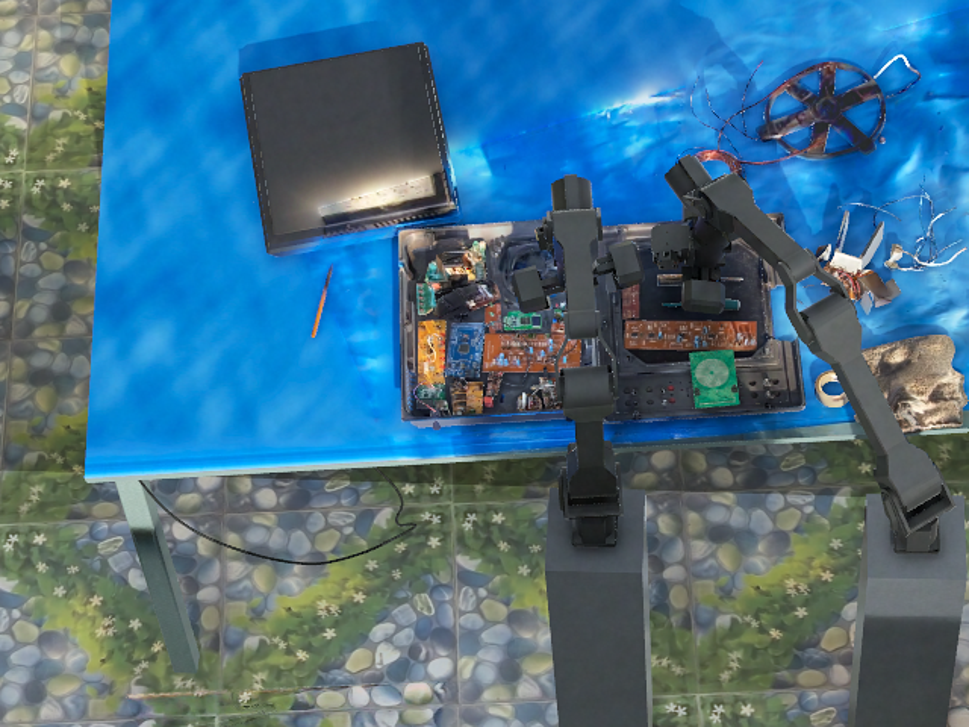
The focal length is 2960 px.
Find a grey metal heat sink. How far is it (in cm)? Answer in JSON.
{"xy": [875, 238], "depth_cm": 449.7}
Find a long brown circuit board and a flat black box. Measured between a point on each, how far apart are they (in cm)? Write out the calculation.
Long brown circuit board: pixel (697, 330), depth: about 445.4 cm
Flat black box: pixel (392, 164), depth: about 461.9 cm
Offset in the image plane: about 53.2 cm
Depth offset = 461.9 - 445.4 = 16.5 cm
Total distance = sqrt(offset in the image plane^2 + depth offset^2) = sqrt(53.2^2 + 16.5^2) = 55.7 cm
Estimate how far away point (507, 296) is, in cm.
451.5
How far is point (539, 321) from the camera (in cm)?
447.9
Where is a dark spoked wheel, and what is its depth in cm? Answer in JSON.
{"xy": [821, 114], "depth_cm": 467.5}
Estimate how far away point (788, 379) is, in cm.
439.5
